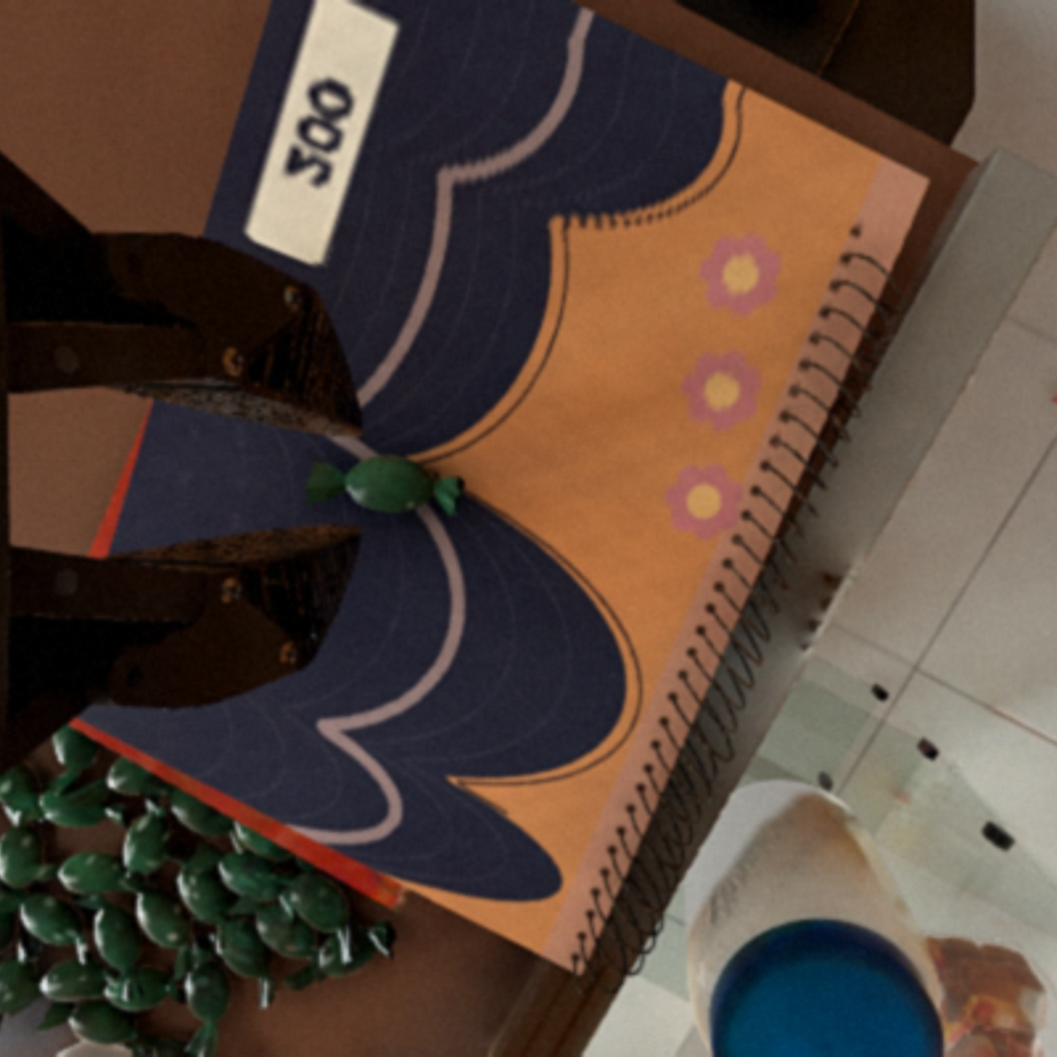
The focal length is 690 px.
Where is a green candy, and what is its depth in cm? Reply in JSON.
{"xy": [170, 910], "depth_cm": 28.1}
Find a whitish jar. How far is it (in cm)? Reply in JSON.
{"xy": [754, 844], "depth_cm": 43.0}
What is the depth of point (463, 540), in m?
0.219
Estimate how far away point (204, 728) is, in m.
0.233
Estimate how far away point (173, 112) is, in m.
0.252
